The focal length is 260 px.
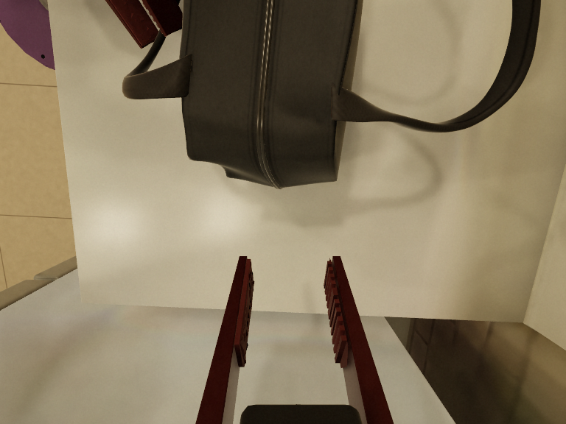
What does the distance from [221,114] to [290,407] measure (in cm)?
13.8

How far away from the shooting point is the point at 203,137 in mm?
155

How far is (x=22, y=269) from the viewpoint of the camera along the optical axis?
130.1cm

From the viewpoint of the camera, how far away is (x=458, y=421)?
0.504 metres

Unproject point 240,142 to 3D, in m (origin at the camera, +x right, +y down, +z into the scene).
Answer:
(-0.026, -0.042, 0.154)

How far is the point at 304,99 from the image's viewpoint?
0.470 ft

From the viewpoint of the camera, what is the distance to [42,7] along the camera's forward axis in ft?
2.629

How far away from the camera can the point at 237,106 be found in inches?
5.67

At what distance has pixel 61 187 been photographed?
1.220 meters

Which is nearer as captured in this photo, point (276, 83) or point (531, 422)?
point (276, 83)

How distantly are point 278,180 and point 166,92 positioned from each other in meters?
0.090

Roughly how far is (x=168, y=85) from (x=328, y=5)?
0.303ft

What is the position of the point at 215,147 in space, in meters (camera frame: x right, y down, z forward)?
(-0.042, -0.040, 0.159)

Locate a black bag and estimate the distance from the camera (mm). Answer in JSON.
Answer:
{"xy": [272, 54], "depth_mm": 138}

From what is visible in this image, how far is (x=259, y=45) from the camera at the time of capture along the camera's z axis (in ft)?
0.450

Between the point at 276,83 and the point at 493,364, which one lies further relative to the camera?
the point at 493,364

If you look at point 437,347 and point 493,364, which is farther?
point 437,347

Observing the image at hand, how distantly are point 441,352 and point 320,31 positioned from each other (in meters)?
0.680
